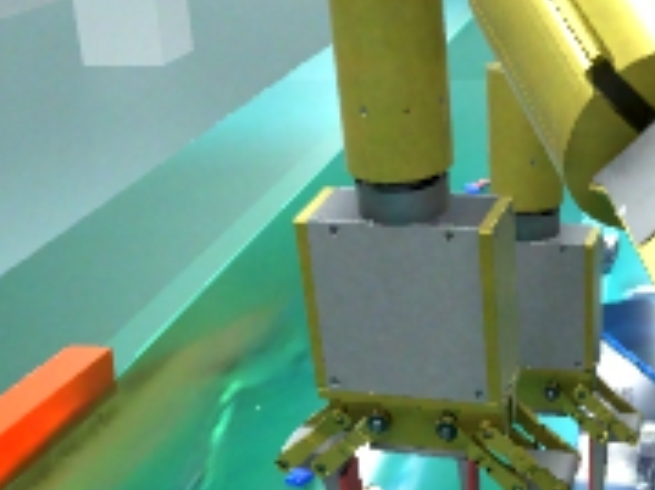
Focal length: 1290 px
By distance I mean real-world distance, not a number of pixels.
Straight-line distance, the spot at (x=404, y=349) to the spot at (x=532, y=85): 22.2 cm.
Measured in 3D, the distance from the spot at (x=481, y=224) to the spot at (x=389, y=393) is 9.9 cm.
From the camera's viewpoint, the closer of the spot at (x=532, y=85) and the spot at (x=488, y=418) is the spot at (x=532, y=85).
A straight line from the spot at (x=408, y=426) to the spot at (x=631, y=363) would be 45.4 cm long.
The estimated depth of the spot at (x=389, y=393) from the camera is 60.4 cm.
In this photo, of the spot at (x=481, y=224) and the spot at (x=631, y=363), the more distant one is the spot at (x=631, y=363).
